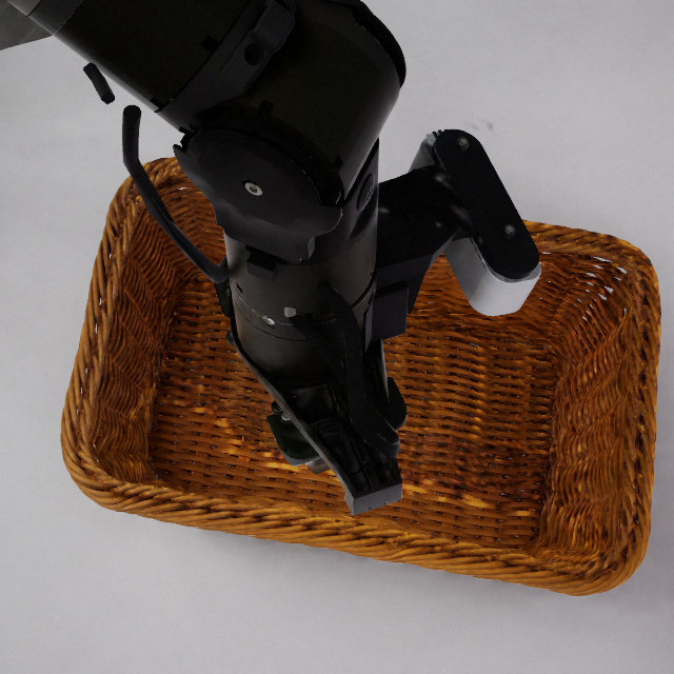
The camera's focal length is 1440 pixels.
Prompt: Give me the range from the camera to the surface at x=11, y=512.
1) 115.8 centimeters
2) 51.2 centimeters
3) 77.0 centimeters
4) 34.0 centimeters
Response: 3) 77.0 centimeters

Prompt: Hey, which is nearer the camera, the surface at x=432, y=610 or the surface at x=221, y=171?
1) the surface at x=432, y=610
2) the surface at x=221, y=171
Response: 2) the surface at x=221, y=171

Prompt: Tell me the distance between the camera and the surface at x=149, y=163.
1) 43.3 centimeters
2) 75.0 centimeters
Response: 2) 75.0 centimeters

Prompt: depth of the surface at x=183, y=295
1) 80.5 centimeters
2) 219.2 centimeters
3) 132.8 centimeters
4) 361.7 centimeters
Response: 1) 80.5 centimeters

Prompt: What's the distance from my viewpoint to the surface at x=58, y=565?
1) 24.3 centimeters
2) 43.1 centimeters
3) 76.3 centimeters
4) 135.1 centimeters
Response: 3) 76.3 centimeters

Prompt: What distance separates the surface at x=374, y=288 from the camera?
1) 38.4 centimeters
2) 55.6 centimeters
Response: 2) 55.6 centimeters

